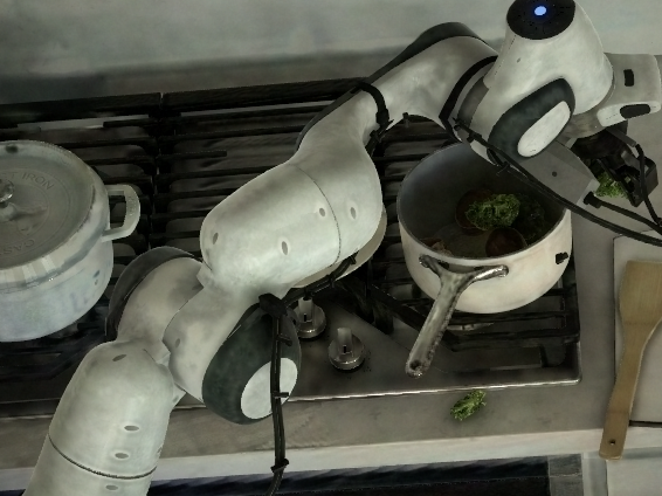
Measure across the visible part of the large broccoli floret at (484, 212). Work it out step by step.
Physical size ≈ 6.4 cm
Endpoints: (465, 215), (519, 208)
Size in pixels = √((519 − 465)² + (215 − 208)²) = 54 px
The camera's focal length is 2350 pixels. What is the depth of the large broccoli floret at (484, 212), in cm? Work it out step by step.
Distance = focal length × physical size / size in pixels = 2350 × 6.4 / 54 = 278.5 cm
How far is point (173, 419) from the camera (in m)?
2.73
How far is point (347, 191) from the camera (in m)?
2.26
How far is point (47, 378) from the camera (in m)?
2.75
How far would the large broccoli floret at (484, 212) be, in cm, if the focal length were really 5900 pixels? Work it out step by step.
Distance = focal length × physical size / size in pixels = 5900 × 6.4 / 54 = 699.3 cm
